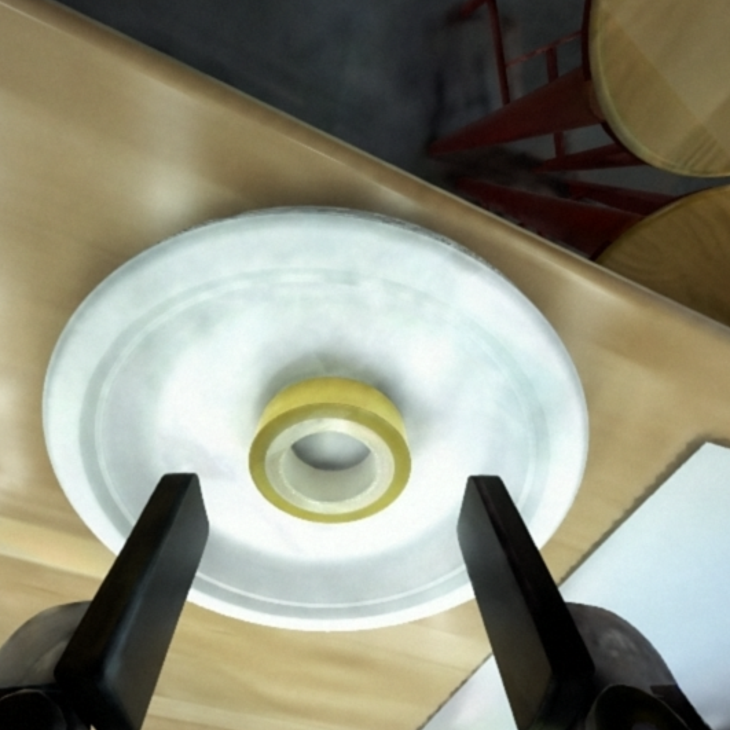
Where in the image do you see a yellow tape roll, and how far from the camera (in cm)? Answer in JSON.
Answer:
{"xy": [323, 403], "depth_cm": 9.2}

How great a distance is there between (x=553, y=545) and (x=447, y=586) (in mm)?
58

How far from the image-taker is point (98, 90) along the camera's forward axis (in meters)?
0.074

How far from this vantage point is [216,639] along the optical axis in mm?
194

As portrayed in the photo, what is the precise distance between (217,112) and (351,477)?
107 mm

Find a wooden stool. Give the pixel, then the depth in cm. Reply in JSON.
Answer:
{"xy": [688, 114], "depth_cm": 36.1}

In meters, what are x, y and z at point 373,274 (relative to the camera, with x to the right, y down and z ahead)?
(0.001, -0.020, 0.075)

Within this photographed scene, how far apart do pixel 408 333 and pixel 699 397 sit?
0.104m

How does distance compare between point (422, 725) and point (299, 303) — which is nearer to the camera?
point (299, 303)

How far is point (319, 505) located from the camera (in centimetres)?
11.1

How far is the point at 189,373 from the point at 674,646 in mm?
268

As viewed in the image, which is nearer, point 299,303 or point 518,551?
point 518,551

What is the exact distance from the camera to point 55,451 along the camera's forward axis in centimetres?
9.6

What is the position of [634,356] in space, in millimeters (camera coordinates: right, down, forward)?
(83, -4, 119)

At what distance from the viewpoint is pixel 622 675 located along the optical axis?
0.059 m

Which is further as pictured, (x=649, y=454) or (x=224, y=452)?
(x=649, y=454)

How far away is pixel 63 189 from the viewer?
0.275ft

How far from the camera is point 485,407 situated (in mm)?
112

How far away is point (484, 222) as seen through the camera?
97mm
